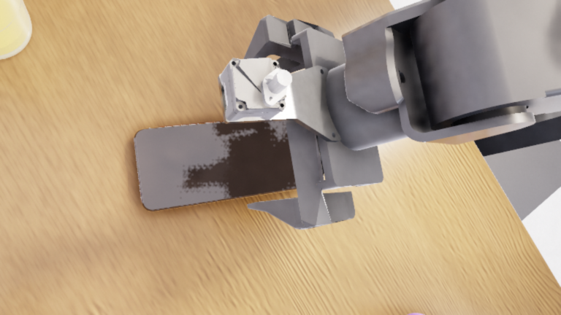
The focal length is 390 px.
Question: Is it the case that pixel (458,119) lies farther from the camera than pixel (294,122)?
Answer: No.

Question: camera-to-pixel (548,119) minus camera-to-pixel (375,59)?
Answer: Just about 63 cm.

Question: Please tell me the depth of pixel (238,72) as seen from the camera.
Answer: Estimated at 18 cm.

